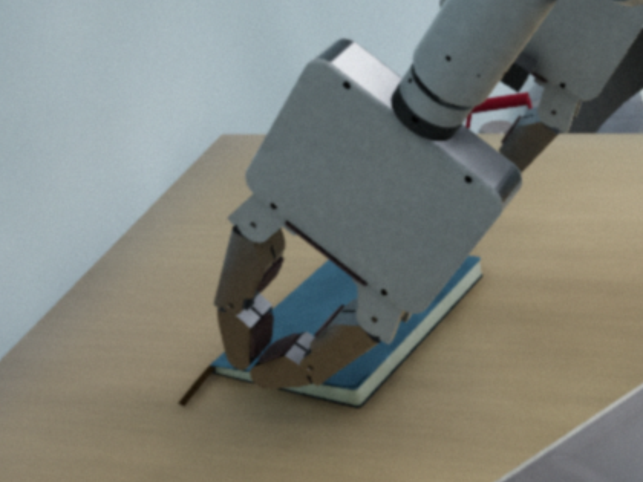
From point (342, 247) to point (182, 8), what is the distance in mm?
673

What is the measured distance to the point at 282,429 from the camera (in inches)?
39.00

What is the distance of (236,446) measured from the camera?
3.222 ft

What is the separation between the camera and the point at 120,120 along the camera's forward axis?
1.33 m

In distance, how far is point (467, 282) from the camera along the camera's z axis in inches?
44.05

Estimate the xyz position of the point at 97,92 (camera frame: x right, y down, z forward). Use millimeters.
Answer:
(-226, -150, 1293)

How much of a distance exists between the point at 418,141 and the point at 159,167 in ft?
2.21

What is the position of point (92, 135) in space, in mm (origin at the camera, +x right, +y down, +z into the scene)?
(-229, -106, 1287)

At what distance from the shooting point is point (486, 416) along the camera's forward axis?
3.142ft

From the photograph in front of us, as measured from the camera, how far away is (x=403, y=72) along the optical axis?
2.16 m

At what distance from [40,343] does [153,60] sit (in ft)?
1.22

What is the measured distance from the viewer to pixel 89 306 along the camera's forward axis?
1.22 m

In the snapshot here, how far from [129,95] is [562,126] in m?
0.50

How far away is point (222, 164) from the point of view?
1.46 meters

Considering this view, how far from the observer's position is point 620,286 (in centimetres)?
108.6

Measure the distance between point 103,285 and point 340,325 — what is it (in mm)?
422

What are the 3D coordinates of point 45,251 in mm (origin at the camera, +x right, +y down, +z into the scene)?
(-261, 10, 1218)
